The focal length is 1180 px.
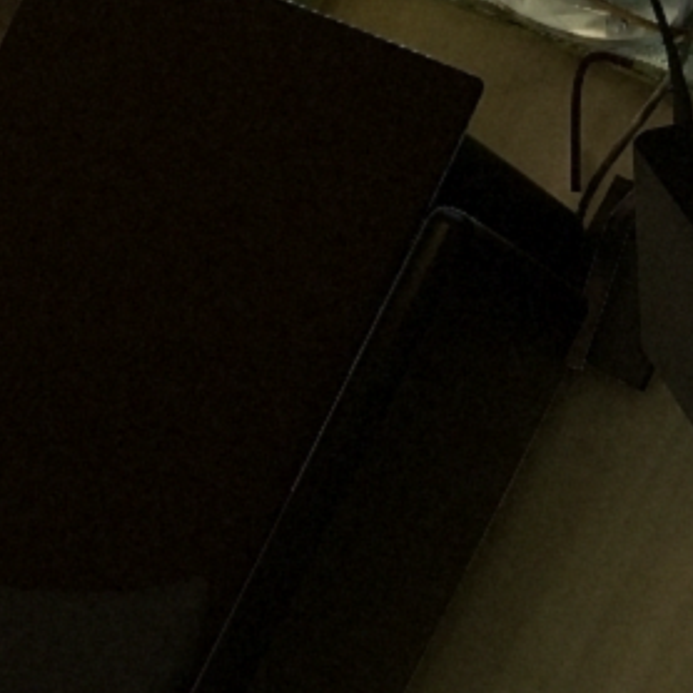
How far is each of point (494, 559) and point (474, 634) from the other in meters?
0.045

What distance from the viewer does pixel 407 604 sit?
2.146ft

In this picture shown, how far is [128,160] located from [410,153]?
16.4cm

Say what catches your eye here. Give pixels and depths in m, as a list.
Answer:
- computer (200, 193): 0.615 m

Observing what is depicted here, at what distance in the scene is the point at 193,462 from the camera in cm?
61.0

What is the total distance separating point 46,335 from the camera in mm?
647

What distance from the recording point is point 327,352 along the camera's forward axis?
57.4cm

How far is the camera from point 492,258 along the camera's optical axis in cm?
56.2

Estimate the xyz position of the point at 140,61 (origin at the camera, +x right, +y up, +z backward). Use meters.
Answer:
(-0.111, 0.154, -0.643)

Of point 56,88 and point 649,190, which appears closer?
point 649,190

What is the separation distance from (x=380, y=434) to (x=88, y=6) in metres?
0.302

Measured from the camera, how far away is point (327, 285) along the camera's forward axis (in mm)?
577

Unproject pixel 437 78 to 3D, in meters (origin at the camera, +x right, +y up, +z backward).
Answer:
(0.044, 0.128, -0.563)

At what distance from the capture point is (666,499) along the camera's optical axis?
65.6cm

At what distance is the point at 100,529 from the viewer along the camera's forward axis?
25.28 inches

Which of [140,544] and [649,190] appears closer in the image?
[649,190]

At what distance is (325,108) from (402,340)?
130mm

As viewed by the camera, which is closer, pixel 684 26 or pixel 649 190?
pixel 649 190
